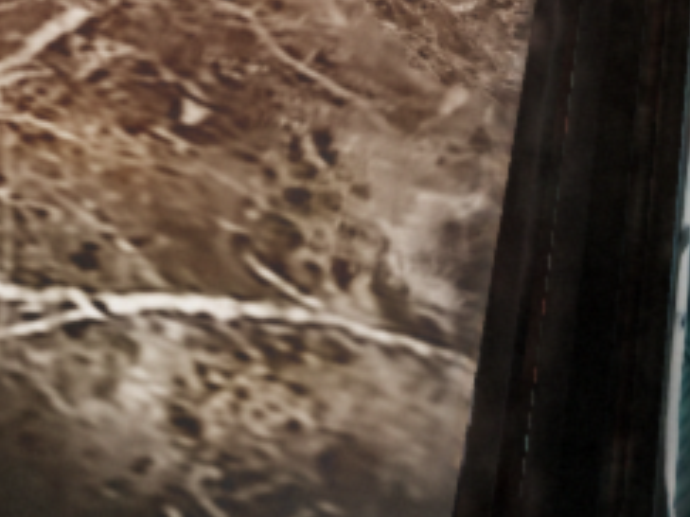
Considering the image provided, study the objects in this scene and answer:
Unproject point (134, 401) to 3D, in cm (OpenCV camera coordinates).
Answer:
(-5.7, 3.9, 31.9)

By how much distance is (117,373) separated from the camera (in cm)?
32.0

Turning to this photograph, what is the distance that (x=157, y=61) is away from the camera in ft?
1.152

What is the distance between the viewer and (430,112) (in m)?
0.374

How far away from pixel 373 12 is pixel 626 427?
166 mm

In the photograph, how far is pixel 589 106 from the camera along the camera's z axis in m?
0.405

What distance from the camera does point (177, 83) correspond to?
1.151 ft

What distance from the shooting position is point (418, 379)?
1.136 ft

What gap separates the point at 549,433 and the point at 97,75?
171mm

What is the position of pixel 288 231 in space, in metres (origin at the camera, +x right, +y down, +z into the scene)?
(-0.017, -0.008, 0.348)

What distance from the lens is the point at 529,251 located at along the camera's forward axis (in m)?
0.393

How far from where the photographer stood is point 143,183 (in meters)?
0.338

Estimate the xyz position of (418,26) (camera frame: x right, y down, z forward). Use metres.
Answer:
(0.023, -0.074, 0.382)

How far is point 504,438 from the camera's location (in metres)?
0.371
